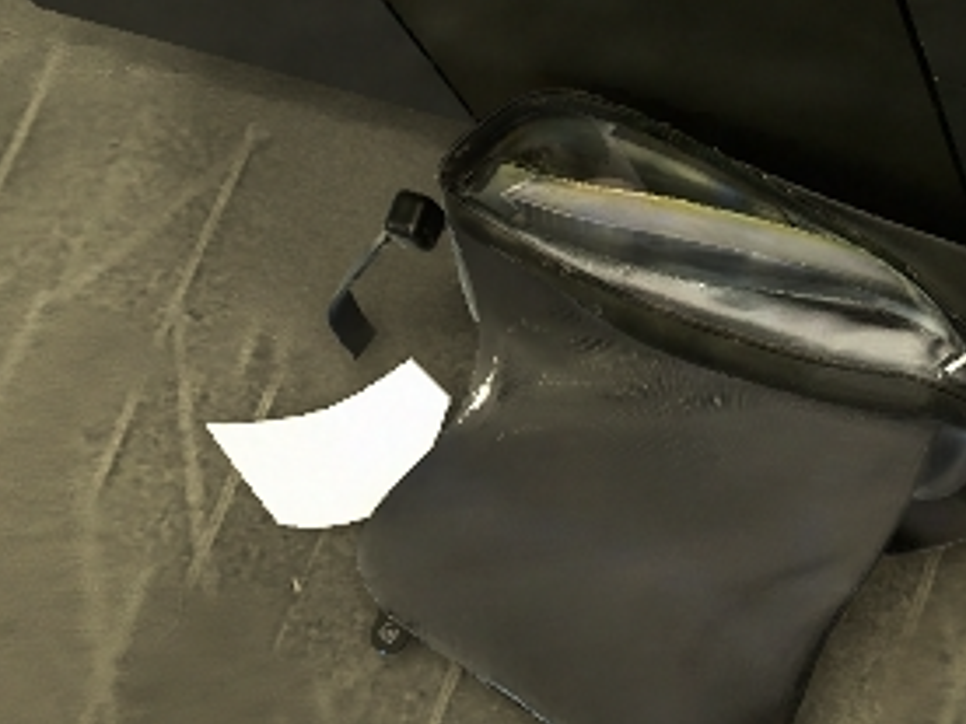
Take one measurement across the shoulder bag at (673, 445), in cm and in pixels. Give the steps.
Physical span ≈ 40.8 cm
Opposite edges: (385, 221), (860, 590)
Span in the image = √((860 − 385)² + (590 − 221)²) = 601 px
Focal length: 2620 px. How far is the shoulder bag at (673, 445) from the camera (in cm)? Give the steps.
Distance from the camera = focal length × physical span ÷ span in the image = 2620 × 40.8 ÷ 601 = 177.9 cm
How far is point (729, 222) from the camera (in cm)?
172.6
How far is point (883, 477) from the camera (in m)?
1.72
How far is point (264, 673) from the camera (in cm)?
194.1
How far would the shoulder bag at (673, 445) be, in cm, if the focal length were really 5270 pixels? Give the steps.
Distance from the camera = focal length × physical span ÷ span in the image = 5270 × 40.8 ÷ 601 = 357.8 cm
